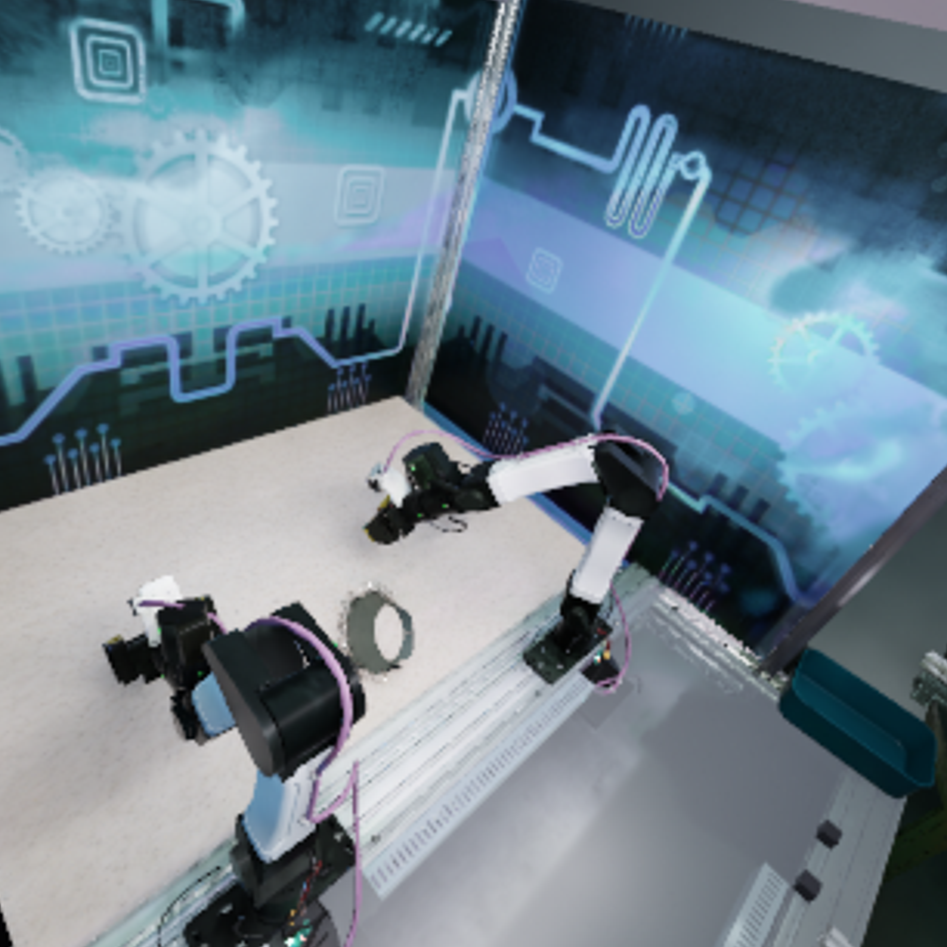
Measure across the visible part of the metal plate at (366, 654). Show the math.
Physical size ≈ 16.3 cm
Edge pixels: (349, 593), (399, 668)
Size in pixels = √((399 - 349)² + (668 - 593)²) = 90 px
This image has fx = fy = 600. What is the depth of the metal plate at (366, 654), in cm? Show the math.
Depth = focal length × physical size / size in pixels = 600 × 16.3 / 90 = 108.7 cm
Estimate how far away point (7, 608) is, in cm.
92.1
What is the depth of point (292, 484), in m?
1.284
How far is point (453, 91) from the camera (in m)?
1.219
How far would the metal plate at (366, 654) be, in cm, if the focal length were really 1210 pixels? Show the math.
Depth = focal length × physical size / size in pixels = 1210 × 16.3 / 90 = 219.1 cm
